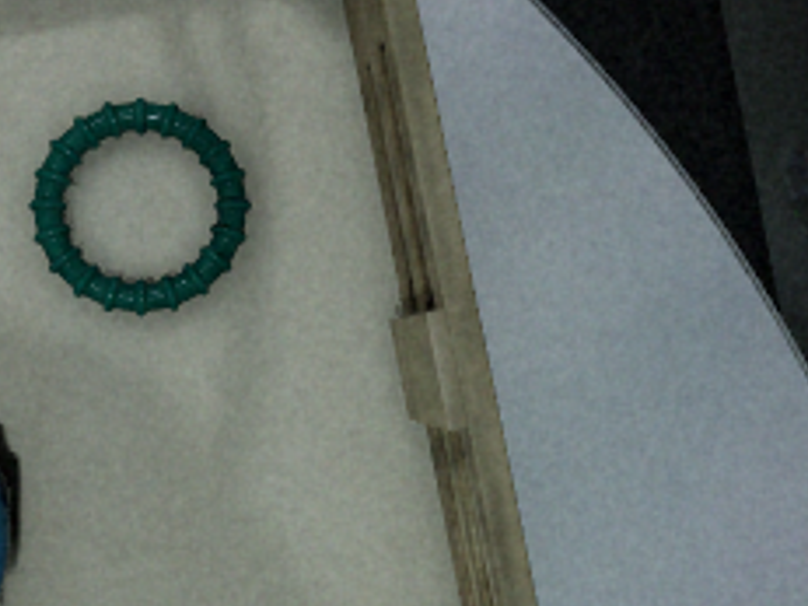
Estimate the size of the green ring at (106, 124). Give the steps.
True size ≈ 6.1 cm
Edge pixels: (35, 227), (244, 186)
Size in pixels = √((244 - 35)² + (227 - 186)²) = 213 px
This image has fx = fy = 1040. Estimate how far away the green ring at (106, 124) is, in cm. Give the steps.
Distance from the camera = focal length × true size / size in pixels = 1040 × 6.1 / 213 = 29.8 cm
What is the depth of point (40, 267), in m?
0.30
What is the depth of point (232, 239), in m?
0.30
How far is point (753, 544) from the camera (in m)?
0.32
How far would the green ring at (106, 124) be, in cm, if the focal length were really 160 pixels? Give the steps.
Distance from the camera = focal length × true size / size in pixels = 160 × 6.1 / 213 = 4.6 cm
